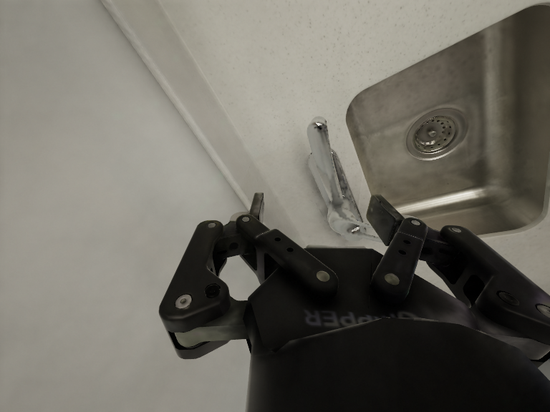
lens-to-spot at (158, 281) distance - 23 centimetres
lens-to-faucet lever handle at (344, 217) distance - 37 centimetres
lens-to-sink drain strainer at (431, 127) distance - 49 centimetres
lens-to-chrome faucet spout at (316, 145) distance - 26 centimetres
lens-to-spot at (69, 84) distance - 21 centimetres
